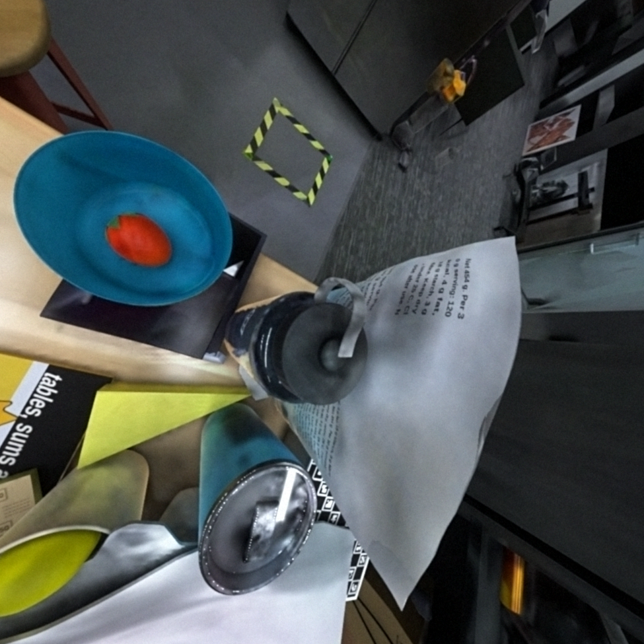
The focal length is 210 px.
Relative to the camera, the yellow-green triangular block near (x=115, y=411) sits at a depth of 21.2 centimetres.
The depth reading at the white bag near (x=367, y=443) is 15.1 centimetres.
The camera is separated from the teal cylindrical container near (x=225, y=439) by 20.6 centimetres.
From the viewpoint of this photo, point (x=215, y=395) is 25.9 centimetres away.
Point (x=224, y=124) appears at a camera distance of 121.6 centimetres.
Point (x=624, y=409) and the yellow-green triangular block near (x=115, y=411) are 74.4 centimetres apart.
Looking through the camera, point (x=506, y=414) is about 49.9 centimetres away.
